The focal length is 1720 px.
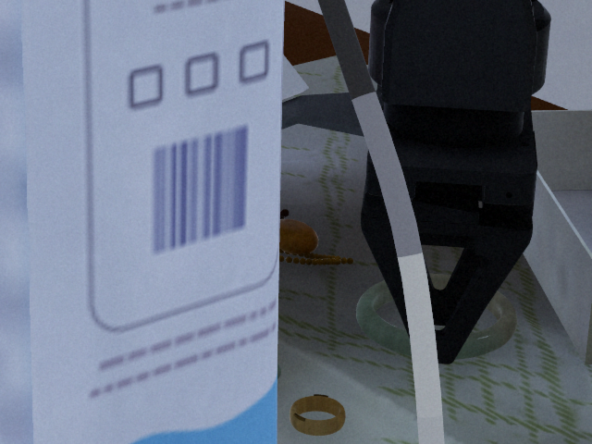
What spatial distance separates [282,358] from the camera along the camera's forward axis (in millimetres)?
745

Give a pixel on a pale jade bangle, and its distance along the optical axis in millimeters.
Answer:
(400, 336), 742 millimeters

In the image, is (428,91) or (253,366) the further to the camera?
(428,91)

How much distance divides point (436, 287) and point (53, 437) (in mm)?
445

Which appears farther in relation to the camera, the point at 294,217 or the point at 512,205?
the point at 294,217

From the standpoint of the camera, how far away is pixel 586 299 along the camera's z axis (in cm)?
73.6

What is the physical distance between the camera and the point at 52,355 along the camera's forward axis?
36.0cm

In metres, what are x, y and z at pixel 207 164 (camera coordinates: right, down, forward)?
(-0.019, -0.012, 0.367)

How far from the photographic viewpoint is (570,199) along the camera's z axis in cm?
90.3

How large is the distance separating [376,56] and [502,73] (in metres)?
0.05

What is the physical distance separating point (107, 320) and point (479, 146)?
13.18 inches

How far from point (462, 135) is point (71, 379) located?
33.5 centimetres

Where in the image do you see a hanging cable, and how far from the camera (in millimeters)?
[345,51], 373 millimeters

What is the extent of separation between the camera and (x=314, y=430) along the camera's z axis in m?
0.68

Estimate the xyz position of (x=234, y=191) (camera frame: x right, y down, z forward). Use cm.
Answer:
(-1.3, -0.7, 37.5)

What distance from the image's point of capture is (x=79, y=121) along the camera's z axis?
34.2 centimetres

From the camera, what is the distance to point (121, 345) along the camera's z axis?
0.37m

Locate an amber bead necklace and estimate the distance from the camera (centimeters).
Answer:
(290, 234), 83.1 centimeters

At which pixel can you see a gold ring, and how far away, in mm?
(337, 408), 693 mm

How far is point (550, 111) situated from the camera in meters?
0.90
